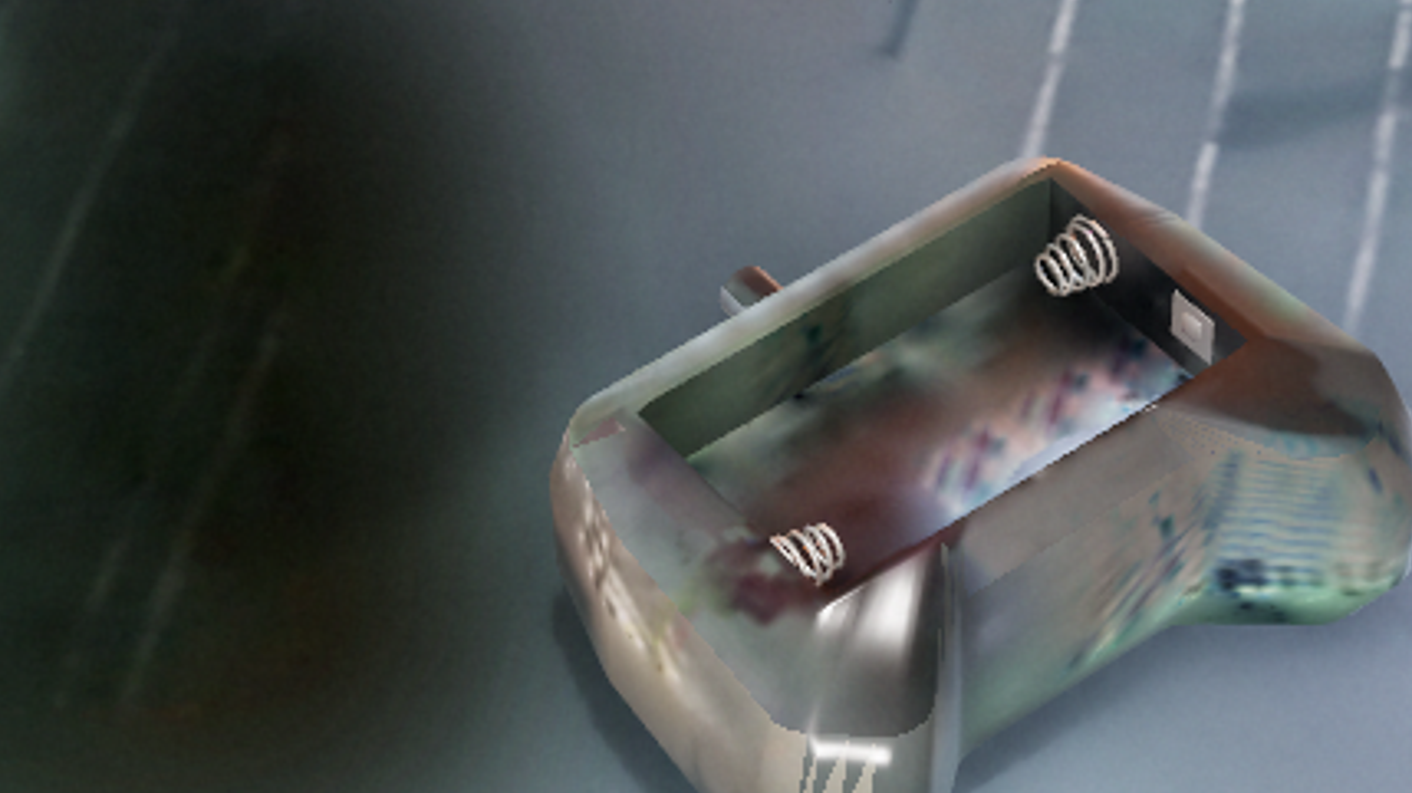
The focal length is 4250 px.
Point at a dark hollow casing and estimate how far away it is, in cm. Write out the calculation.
Pixel: (942, 412)
Edge pixels: (632, 708), (1282, 289)
Size in pixels = √((1282 − 632)² + (708 − 289)²) = 773 px
True size ≈ 8.0 cm
Depth = focal length × true size / size in pixels = 4250 × 8.0 / 773 = 44.0 cm
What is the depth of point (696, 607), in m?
0.41
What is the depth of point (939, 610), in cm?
41.0
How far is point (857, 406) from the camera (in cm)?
44.2
